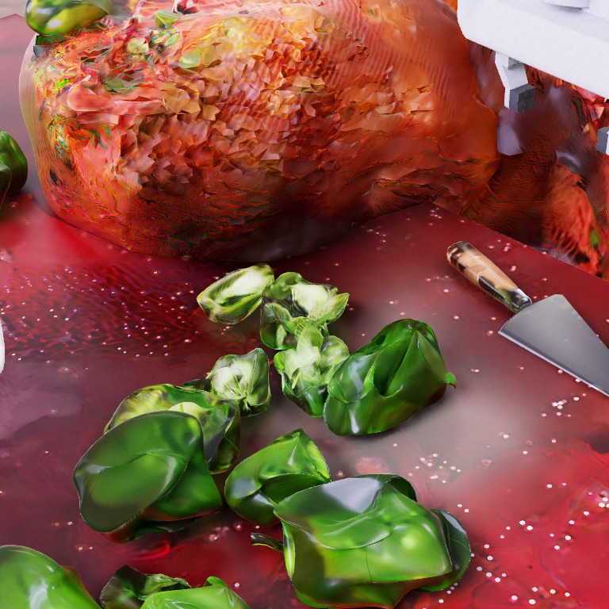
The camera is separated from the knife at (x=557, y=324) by 93.1 cm.
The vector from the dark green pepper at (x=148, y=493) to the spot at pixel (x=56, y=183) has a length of 55.3 cm.
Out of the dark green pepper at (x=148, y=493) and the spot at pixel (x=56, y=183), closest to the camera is the dark green pepper at (x=148, y=493).
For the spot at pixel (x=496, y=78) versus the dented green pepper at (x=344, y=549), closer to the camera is the dented green pepper at (x=344, y=549).
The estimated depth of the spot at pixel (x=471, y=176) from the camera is 116.8 cm.
